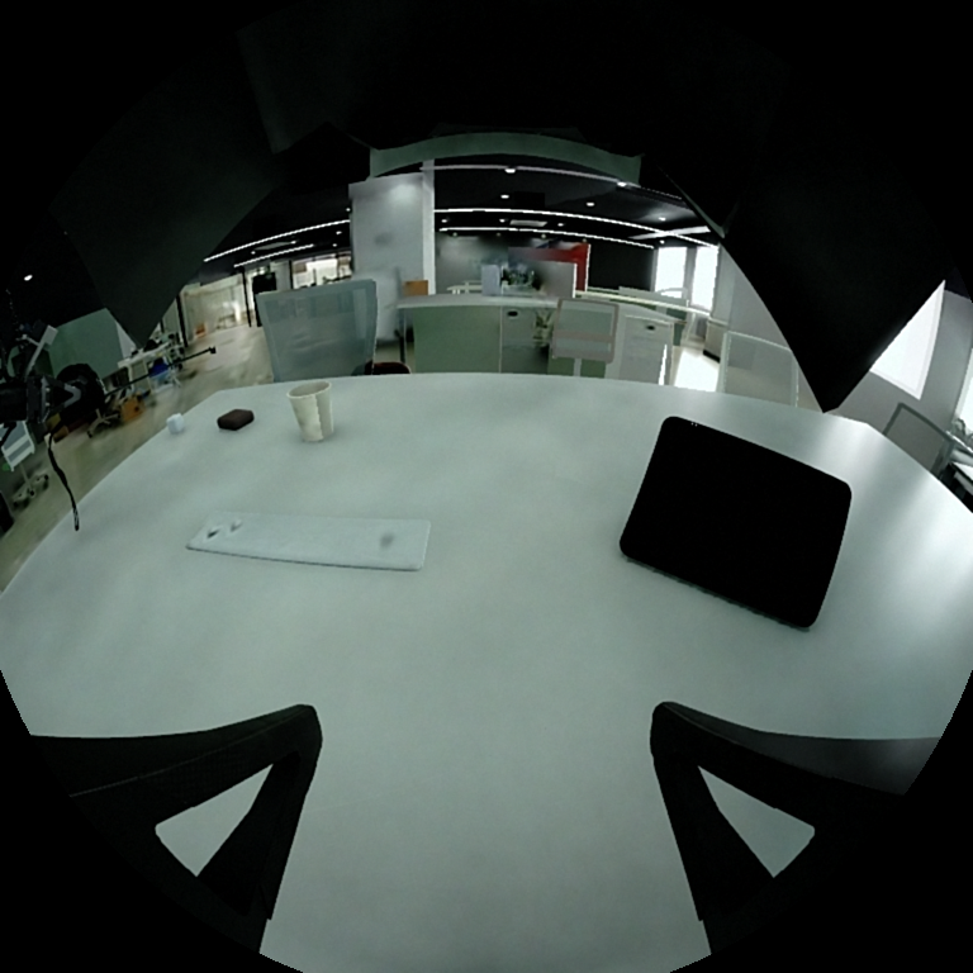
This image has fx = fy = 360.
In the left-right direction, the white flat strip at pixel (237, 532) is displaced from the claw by 28.3 cm left.
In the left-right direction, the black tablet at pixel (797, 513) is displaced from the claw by 29.6 cm right.
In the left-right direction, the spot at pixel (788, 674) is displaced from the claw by 25.5 cm right.
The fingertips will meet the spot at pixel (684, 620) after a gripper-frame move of 17.0 cm right, 6.2 cm down and 17.8 cm forward.
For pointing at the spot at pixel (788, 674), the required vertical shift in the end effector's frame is down.
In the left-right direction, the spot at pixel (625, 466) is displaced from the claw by 19.1 cm right.
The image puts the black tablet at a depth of 24.9 cm.
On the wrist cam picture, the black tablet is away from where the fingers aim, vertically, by 2.7 cm up.
